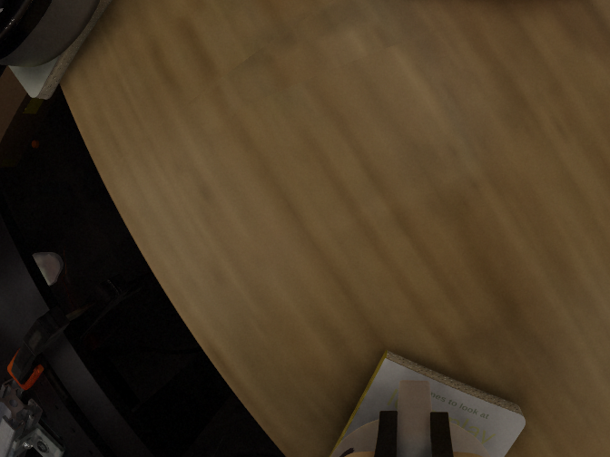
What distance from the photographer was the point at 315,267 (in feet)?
0.850

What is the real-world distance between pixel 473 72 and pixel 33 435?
489mm

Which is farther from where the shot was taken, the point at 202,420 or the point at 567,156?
the point at 202,420

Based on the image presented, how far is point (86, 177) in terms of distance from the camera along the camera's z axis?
120.6 cm

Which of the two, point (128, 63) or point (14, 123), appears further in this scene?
point (14, 123)

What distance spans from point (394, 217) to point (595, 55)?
14.1cm

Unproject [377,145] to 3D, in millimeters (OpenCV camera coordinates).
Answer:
(37, -43, 241)

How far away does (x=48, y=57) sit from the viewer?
261mm

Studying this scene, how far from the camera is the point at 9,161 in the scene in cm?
121.7

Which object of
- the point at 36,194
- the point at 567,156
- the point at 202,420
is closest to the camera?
the point at 567,156

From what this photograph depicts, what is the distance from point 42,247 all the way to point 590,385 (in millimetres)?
1412

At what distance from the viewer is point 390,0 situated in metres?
0.228

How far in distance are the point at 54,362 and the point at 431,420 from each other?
37.2 centimetres

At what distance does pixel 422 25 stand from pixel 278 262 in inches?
5.88

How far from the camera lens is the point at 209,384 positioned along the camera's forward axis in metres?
0.636

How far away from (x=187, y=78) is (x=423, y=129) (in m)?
0.138

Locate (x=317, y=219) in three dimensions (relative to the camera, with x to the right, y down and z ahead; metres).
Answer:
(0.007, -0.005, 0.255)

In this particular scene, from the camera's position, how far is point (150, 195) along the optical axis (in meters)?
0.278

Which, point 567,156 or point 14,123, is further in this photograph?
point 14,123

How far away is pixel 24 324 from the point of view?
0.401 m

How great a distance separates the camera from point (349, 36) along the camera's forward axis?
0.775 feet

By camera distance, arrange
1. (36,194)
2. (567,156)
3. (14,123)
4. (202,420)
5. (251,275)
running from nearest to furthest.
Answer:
1. (567,156)
2. (251,275)
3. (202,420)
4. (14,123)
5. (36,194)

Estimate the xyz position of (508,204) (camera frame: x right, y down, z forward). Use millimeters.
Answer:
(104, -11, 229)
